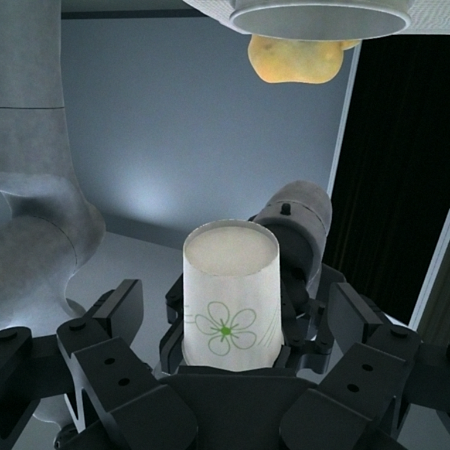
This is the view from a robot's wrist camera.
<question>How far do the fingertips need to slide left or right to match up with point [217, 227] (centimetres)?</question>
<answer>Best guess: 1 cm to the left.</answer>
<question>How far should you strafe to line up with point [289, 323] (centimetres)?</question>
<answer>Roughly 4 cm to the right.</answer>
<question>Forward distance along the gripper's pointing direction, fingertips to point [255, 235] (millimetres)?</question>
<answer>45 mm.</answer>
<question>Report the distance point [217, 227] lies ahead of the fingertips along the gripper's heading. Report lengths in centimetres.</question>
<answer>5 cm in the pointing direction.</answer>
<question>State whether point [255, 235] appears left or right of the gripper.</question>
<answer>The answer is right.</answer>
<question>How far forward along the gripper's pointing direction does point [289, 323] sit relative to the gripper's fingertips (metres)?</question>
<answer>Approximately 0.07 m.</answer>
